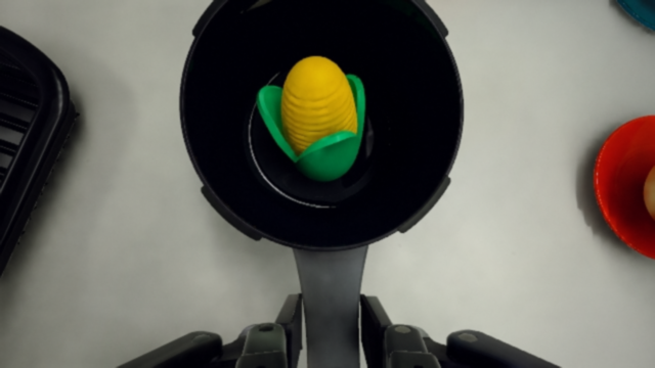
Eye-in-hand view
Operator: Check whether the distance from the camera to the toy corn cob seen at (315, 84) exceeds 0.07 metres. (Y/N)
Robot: Y
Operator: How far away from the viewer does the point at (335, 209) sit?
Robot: 0.182 metres
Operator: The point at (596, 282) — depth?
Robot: 0.186 metres
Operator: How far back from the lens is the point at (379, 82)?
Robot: 0.175 metres
